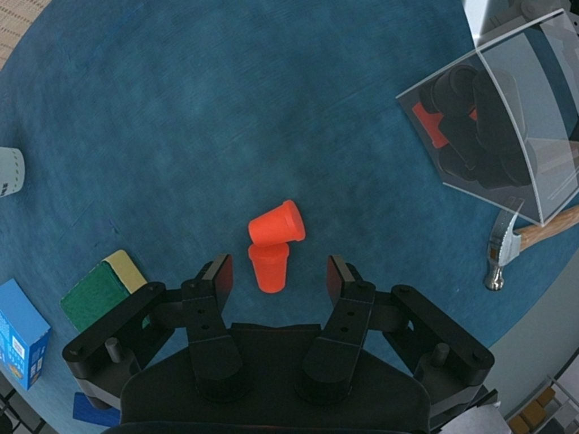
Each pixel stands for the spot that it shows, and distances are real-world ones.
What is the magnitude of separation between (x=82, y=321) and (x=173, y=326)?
180mm

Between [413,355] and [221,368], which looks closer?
[221,368]

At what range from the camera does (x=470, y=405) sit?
274mm

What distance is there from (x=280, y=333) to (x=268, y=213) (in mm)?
107

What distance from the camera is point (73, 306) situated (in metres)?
0.171

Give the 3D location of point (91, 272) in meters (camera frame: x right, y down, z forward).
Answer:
(-0.168, 0.047, 0.165)

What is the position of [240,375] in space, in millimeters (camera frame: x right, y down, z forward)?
(-12, 37, 51)

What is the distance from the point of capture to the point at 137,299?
3.38 inches

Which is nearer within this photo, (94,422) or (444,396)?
(444,396)

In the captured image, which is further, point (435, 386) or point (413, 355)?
point (413, 355)

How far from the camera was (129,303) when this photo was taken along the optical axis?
82 millimetres

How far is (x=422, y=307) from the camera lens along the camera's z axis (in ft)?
0.278

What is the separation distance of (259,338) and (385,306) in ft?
0.183

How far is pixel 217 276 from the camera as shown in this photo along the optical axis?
0.116 meters

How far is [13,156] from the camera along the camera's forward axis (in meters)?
0.151

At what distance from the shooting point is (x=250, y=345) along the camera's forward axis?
0.227 feet

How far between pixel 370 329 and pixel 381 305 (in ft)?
0.045
